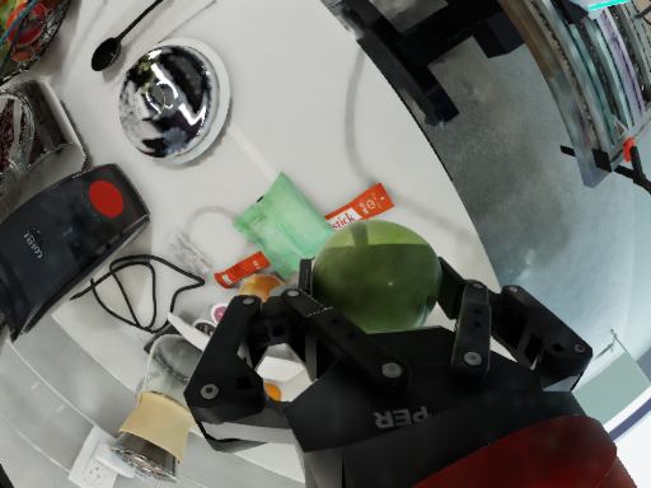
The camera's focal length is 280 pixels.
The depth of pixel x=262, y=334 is 11.1 cm.
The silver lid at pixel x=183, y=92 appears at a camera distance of 23.5 cm.
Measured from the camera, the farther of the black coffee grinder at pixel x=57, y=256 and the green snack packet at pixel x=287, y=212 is the green snack packet.
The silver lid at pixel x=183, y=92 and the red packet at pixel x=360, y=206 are 23.1 cm apart.
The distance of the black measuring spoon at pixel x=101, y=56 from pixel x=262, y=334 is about 39.8 cm.
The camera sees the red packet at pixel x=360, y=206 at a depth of 31.5 cm.
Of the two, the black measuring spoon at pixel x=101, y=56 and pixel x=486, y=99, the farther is pixel x=486, y=99.
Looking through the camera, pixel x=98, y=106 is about 26.6 cm away.
